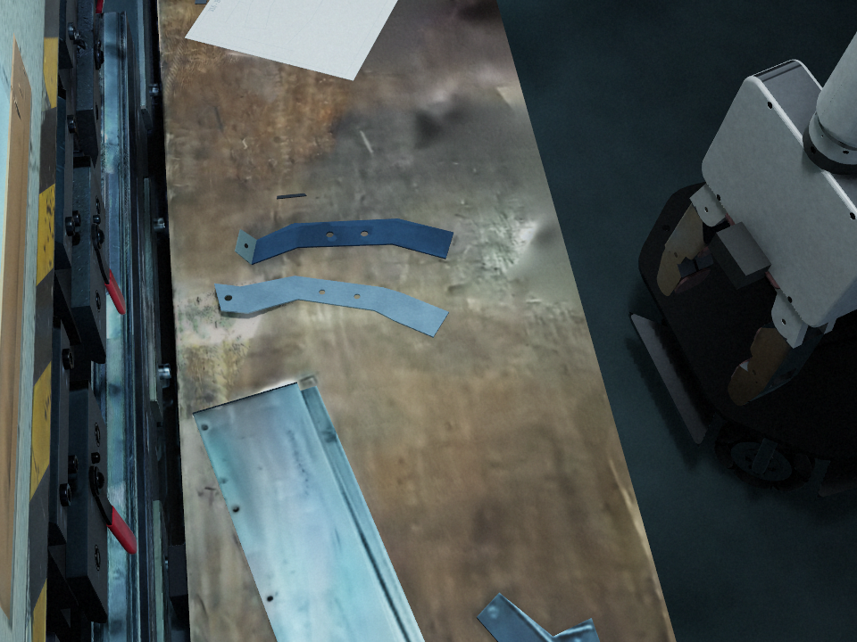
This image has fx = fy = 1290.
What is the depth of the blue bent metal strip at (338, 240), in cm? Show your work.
Physical size ≈ 22.4 cm
Edges: (236, 243), (452, 237)
Size in pixels = √((452 - 236)² + (243 - 237)²) = 216 px
Depth = focal length · physical size / size in pixels = 1290 · 22.4 / 216 = 133.8 cm
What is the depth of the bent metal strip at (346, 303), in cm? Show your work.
Physical size ≈ 23.3 cm
Edges: (215, 288), (446, 316)
Size in pixels = √((446 - 215)² + (316 - 288)²) = 233 px
Depth = focal length · physical size / size in pixels = 1290 · 23.3 / 233 = 129.0 cm
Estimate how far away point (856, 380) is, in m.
1.86
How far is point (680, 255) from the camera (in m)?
1.08
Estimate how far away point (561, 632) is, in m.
1.09
